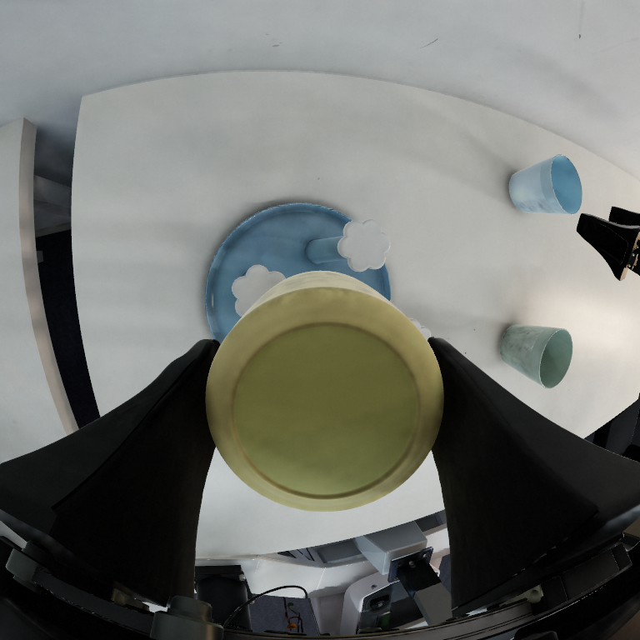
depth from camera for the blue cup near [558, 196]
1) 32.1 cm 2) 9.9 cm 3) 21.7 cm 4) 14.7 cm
1

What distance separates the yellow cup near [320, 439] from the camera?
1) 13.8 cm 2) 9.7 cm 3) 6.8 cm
3

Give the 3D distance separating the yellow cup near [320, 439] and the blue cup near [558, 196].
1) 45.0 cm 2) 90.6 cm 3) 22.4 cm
1

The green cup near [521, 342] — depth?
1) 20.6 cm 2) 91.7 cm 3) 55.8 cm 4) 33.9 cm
4

